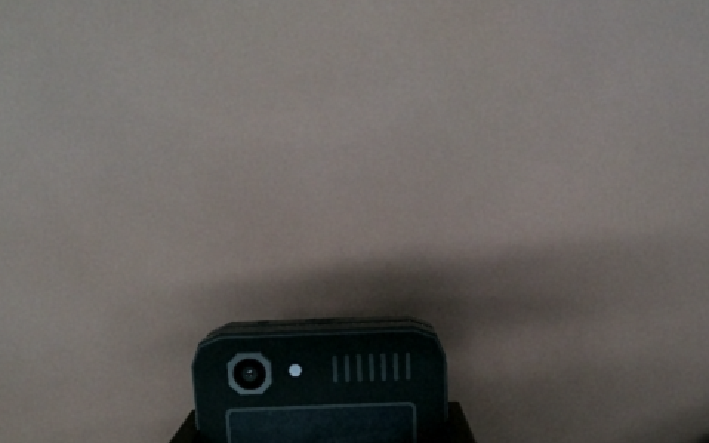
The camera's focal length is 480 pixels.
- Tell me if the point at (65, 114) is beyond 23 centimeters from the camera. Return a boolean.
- false
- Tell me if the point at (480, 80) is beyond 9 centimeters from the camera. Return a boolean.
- true
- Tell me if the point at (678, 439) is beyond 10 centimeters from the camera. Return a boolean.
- true
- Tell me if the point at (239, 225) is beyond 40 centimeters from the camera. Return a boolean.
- false
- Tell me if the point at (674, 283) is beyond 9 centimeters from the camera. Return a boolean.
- true
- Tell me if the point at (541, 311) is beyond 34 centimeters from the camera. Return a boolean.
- false
